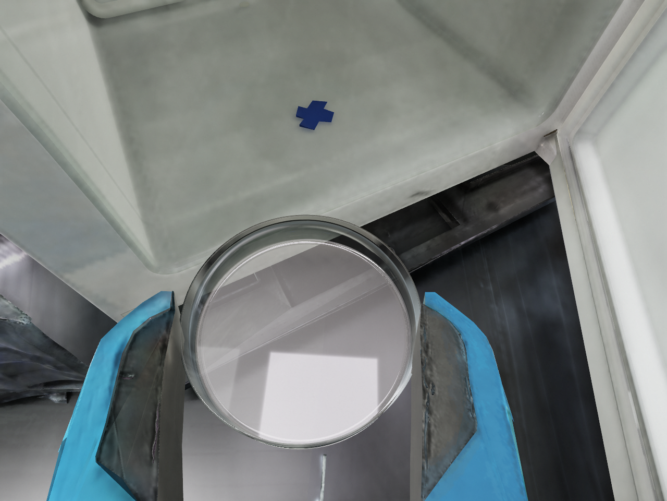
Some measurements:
camera-to-clear petri dish located at x=342, y=354 distance:
14.6 cm.
camera-to-spot at x=564, y=306 distance:
25.9 cm.
camera-to-spot at x=517, y=130 distance:
25.1 cm.
camera-to-spot at x=493, y=194 distance:
29.0 cm.
camera-to-spot at x=305, y=182 distance:
22.0 cm.
camera-to-spot at x=522, y=260 distance:
28.0 cm.
the spot at x=56, y=347 distance to camera:
16.5 cm.
